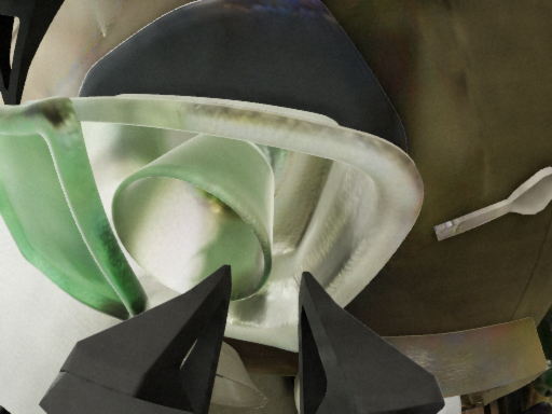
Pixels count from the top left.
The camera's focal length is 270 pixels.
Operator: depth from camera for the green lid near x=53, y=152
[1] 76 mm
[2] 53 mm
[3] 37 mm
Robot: 1
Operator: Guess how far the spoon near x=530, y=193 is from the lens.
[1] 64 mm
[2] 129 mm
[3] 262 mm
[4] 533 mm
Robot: 2
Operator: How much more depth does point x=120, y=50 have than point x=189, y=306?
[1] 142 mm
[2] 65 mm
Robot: 2
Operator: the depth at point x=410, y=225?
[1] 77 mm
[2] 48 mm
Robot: 1
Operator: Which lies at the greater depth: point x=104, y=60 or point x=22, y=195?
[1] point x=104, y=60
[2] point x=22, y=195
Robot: 1
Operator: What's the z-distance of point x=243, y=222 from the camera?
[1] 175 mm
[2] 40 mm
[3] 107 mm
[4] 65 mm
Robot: 1
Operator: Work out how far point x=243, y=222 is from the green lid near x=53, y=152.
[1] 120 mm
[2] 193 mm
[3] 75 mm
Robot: 1
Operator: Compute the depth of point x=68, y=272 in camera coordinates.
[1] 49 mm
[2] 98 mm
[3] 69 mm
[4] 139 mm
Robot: 4
